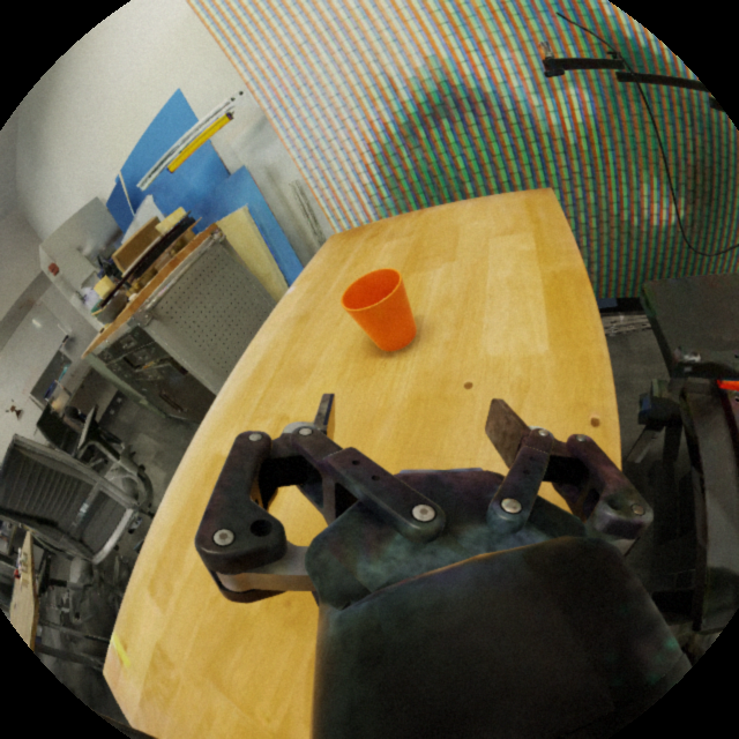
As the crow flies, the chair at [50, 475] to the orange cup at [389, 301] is 135.8 centimeters.
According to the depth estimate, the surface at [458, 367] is 31.9 centimeters from the camera.
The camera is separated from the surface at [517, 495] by 7.4 centimeters.
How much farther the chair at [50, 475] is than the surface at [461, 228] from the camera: 11.6 centimeters.
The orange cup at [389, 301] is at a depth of 31.7 centimeters.
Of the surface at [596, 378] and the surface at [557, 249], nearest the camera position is the surface at [596, 378].
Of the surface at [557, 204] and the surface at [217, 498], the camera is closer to the surface at [217, 498].
